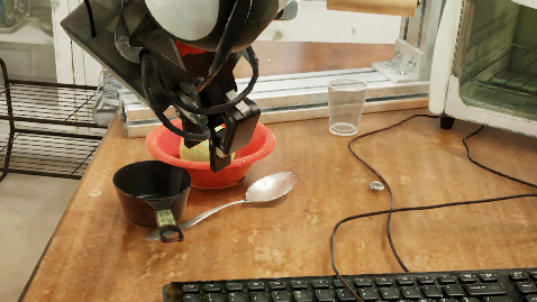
- How long do you think the small clear cup @ x=339, y=107 is?
- 7.7 cm
- Exceeds 3 cm in width: the small clear cup @ x=339, y=107?
- yes
- Would you say the black measuring cup @ x=170, y=184 is wider than 10 cm?
- no
- Next, the distance between the silver spoon @ x=258, y=192 and the small clear cup @ x=339, y=107.
- 20.3 cm
